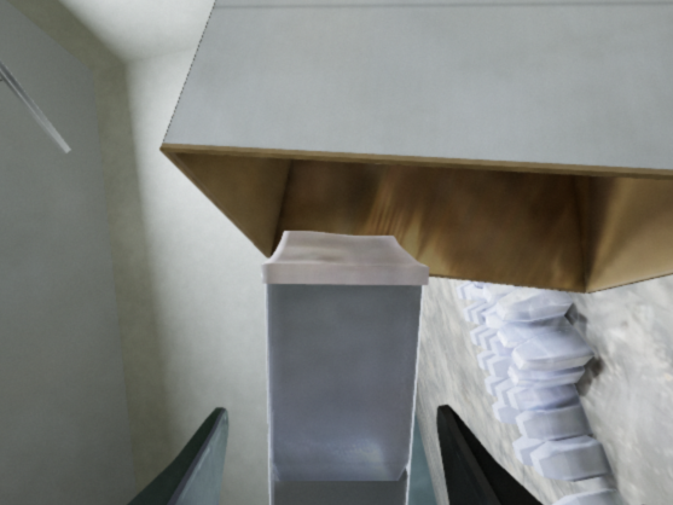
the point at (547, 271) depth: 39.0 centimeters
which farther the point at (562, 469) or the point at (456, 431): the point at (562, 469)
depth margin the point at (466, 410) over the point at (667, 195): 117.8 centimeters
camera depth of the point at (440, 274): 40.3 centimeters
the point at (632, 186) depth (from camera): 32.1 centimeters
